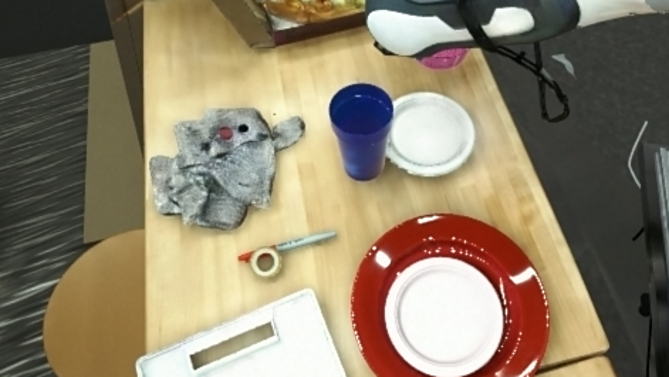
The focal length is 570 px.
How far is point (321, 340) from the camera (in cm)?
74.5
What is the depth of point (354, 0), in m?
1.08
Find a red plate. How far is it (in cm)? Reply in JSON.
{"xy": [516, 359], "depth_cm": 71.9}
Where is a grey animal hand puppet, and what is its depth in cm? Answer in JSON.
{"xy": [199, 189], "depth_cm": 83.9}
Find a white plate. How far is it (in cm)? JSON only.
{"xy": [438, 310], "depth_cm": 76.4}
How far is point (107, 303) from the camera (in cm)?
110.1
